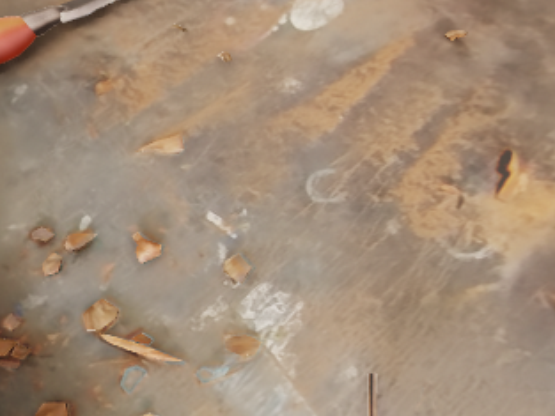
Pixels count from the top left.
**Question:** How much distance lies between pixel (162, 7) and pixel (304, 360), point to point (centimeters)?
**Answer:** 29.9

**Question:** I want to know how far pixel (23, 271) is from the camera. In centimeters, please.
**Answer:** 27.6

**Question:** Is pixel (162, 7) farther from the camera than pixel (144, 312)? Answer yes or no.
**Answer:** yes

**Question:** Estimate how far from the lens pixel (32, 30) is. In centimeters, please.
**Answer:** 35.8

**Question:** is the camera less than 10 centimeters away from pixel (437, 223)
Answer yes or no.
**Answer:** no

